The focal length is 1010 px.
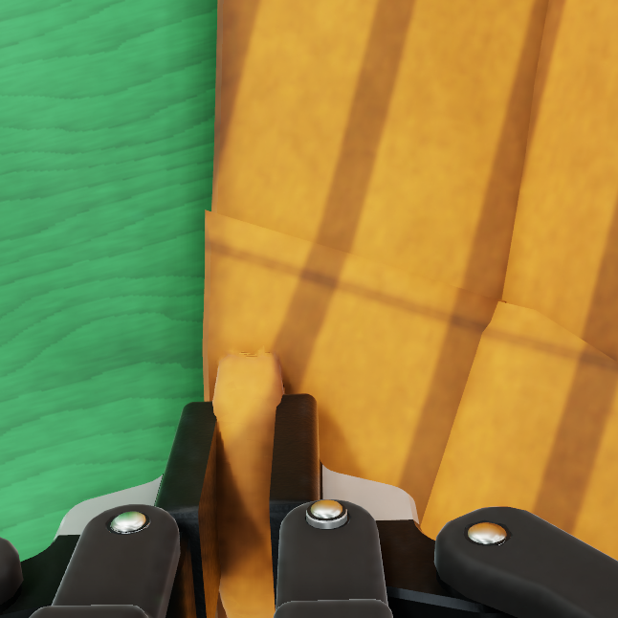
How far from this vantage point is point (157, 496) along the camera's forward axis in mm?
135

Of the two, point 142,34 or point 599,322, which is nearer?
point 599,322

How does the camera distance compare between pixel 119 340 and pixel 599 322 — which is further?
pixel 119 340

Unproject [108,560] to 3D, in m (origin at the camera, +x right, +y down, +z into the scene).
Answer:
(-0.023, 0.029, 0.113)

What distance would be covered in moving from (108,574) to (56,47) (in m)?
0.11

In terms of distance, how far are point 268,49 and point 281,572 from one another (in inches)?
3.78

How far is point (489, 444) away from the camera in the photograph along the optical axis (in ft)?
0.54

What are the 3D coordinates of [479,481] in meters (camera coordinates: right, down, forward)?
(0.028, 0.028, 0.165)

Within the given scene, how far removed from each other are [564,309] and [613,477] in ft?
0.09

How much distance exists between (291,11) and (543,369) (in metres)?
0.07

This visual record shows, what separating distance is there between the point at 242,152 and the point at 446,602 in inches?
3.50

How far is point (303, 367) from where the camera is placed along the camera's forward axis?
16.8 cm

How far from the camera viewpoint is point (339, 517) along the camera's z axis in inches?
4.68

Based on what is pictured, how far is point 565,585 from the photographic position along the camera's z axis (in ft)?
0.34

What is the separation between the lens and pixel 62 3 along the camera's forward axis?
0.18 metres

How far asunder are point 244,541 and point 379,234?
0.06m

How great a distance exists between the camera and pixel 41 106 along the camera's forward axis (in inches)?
7.14

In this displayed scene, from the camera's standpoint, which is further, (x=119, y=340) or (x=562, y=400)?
(x=119, y=340)

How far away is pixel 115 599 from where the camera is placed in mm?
106

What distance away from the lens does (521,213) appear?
17.2 cm

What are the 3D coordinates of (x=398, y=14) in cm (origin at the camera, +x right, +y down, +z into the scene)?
(1.5, -5.0, 17.2)
